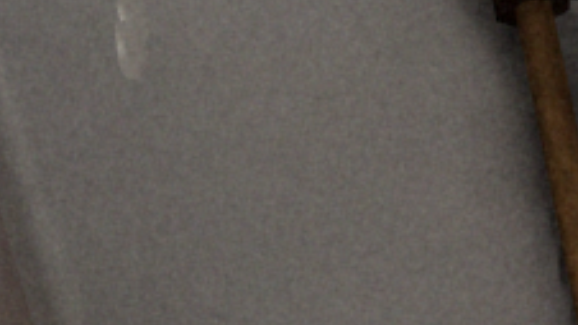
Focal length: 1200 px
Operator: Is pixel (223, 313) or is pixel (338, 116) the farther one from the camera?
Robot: pixel (338, 116)
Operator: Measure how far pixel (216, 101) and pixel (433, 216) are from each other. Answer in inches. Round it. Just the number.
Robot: 2
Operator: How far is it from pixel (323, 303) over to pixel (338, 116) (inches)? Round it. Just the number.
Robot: 2
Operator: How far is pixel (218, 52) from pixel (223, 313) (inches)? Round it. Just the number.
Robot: 2
